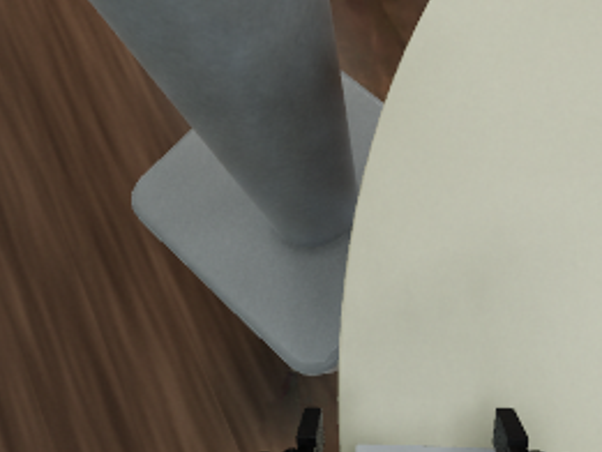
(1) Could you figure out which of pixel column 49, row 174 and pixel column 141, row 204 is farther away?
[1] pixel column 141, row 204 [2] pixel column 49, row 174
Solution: [2] pixel column 49, row 174
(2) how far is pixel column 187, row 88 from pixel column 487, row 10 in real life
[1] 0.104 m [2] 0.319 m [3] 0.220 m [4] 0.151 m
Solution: [3] 0.220 m
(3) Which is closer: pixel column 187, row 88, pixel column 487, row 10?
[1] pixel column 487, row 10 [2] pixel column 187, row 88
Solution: [1] pixel column 487, row 10
